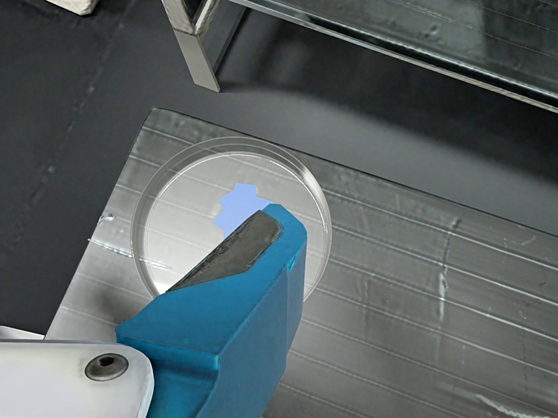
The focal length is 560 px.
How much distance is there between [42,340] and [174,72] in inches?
15.01

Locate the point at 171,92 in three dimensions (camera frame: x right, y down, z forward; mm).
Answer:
(-88, -95, 457)

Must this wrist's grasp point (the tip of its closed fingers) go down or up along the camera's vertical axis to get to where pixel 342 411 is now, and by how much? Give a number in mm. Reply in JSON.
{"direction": "down", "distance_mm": 85}

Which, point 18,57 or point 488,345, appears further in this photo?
point 18,57

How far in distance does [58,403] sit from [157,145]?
0.658ft

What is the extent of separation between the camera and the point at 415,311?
0.258m

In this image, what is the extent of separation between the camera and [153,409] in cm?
10.3

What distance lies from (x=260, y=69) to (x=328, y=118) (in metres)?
0.071

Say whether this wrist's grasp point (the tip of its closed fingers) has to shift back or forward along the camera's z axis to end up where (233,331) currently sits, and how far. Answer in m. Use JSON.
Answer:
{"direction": "back", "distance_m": 0.087}

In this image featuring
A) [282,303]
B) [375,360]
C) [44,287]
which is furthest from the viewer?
[44,287]

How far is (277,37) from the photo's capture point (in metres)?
0.467

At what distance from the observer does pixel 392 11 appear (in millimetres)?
297

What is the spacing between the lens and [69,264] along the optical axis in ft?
1.397

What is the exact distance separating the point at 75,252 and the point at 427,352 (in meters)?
0.285

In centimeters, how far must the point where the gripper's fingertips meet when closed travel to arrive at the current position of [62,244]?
25.3

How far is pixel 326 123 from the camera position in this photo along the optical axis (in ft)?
1.467

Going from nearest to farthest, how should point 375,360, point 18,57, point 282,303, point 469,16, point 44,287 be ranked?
1. point 282,303
2. point 375,360
3. point 469,16
4. point 44,287
5. point 18,57

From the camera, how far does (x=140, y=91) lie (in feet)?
1.503

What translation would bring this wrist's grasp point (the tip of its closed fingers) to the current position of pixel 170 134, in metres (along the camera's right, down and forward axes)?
(0.001, -0.042, 0.079)

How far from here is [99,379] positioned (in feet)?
0.320

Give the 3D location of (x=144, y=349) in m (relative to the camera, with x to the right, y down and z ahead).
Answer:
(-0.027, 0.028, 0.112)

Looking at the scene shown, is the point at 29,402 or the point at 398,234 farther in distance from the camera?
the point at 398,234

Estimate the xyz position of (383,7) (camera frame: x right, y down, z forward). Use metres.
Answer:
(0.056, -0.108, 0.298)

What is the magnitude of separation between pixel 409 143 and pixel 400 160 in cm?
1.5

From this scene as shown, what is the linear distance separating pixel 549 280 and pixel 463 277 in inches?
1.55

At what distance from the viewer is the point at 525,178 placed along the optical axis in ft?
1.413
